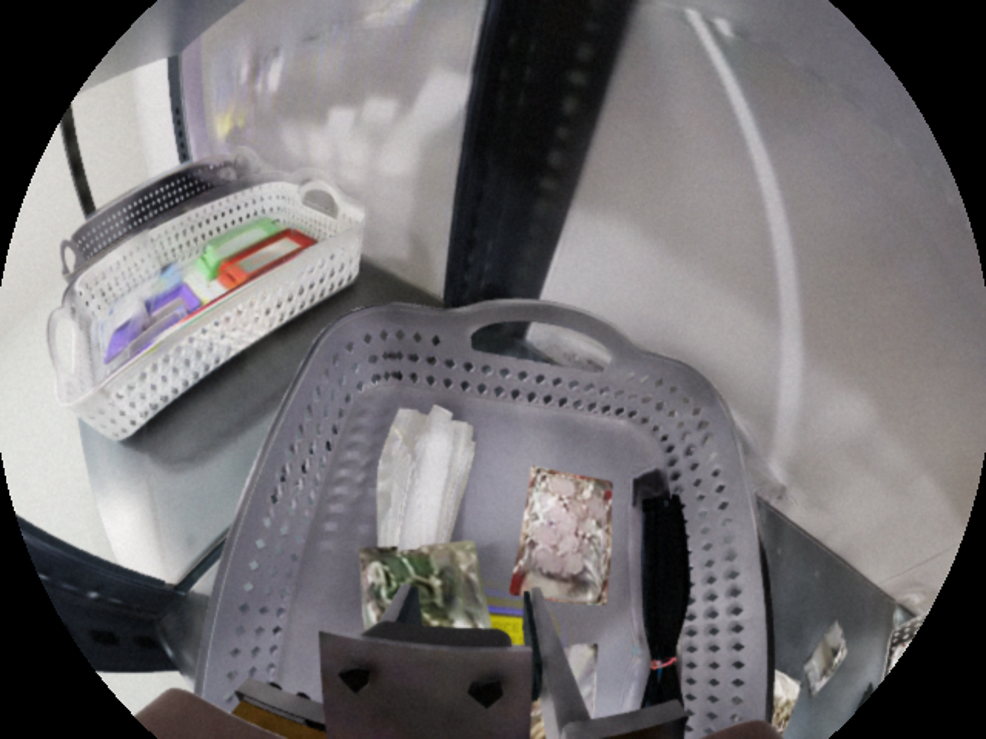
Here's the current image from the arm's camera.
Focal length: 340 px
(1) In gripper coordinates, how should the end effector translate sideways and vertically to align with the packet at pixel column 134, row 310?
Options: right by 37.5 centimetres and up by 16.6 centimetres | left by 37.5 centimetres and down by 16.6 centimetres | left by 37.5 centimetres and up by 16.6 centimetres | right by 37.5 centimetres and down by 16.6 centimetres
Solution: left by 37.5 centimetres and up by 16.6 centimetres
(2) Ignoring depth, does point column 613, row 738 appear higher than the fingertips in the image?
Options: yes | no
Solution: no
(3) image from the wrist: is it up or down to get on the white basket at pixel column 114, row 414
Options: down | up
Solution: up
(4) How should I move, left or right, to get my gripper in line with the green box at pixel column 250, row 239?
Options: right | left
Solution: left
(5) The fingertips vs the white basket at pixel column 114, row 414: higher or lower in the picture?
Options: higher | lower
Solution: lower
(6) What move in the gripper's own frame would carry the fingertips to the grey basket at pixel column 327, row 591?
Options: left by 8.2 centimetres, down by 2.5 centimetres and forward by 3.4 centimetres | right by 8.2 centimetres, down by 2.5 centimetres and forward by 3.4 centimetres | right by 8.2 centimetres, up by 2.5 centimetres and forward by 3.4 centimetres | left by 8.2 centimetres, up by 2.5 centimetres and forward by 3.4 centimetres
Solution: left by 8.2 centimetres, down by 2.5 centimetres and forward by 3.4 centimetres
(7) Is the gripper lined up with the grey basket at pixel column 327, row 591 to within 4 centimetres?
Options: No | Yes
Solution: No
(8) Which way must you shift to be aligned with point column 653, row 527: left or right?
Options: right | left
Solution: right
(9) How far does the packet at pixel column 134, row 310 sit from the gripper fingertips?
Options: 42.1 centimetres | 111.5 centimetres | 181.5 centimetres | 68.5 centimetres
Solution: 42.1 centimetres
